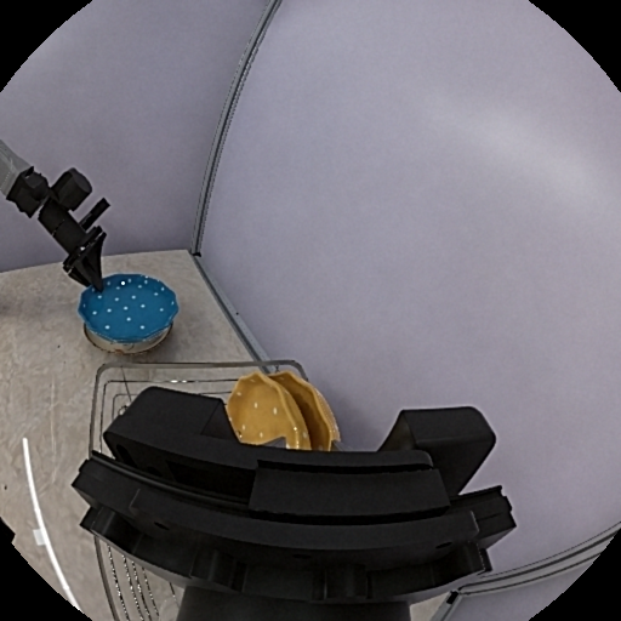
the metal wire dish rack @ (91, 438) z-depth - 192 mm
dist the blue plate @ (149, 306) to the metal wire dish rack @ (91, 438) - 286 mm
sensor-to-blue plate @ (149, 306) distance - 428 mm
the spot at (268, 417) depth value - 286 mm
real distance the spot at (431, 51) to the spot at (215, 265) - 765 mm
